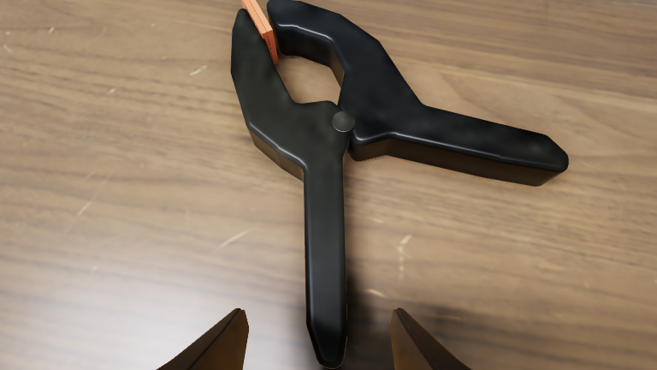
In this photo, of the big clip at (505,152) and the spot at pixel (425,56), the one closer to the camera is the big clip at (505,152).
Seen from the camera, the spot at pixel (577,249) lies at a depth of 167 mm.
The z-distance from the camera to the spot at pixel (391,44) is 202 mm.
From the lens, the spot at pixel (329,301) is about 138 mm away.
